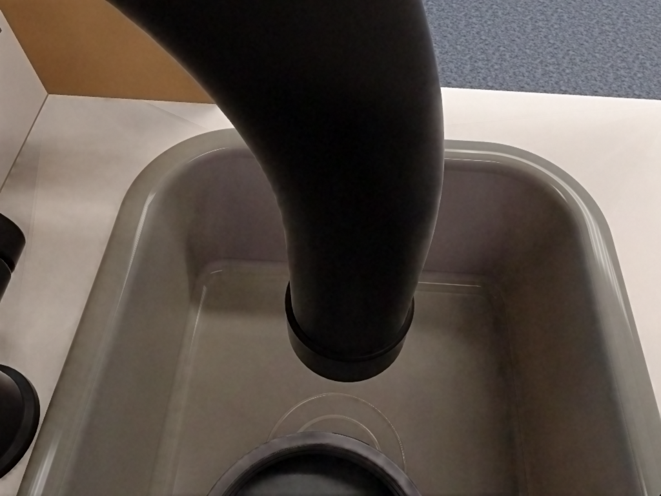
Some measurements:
Depth-wise, the point at x=67, y=475 or the point at x=156, y=145: which comes first?
Answer:
the point at x=67, y=475
Is the point at x=165, y=84 at less than 40cm from the camera? Yes or no?
Answer:
yes
does the point at x=531, y=6 sit further than 80cm away from the lens
Yes or no?
Answer:
yes
Estimate depth: the point at x=310, y=480. Measure in cm.
Answer:
14.7cm
Taking depth into account, what's the distance between the point at x=310, y=480 and the point at x=156, y=145? Measure in cm.
Answer:
13.9cm
What distance is the point at x=559, y=215 from the camera at? Measure in cm.
Answer:
19.7cm
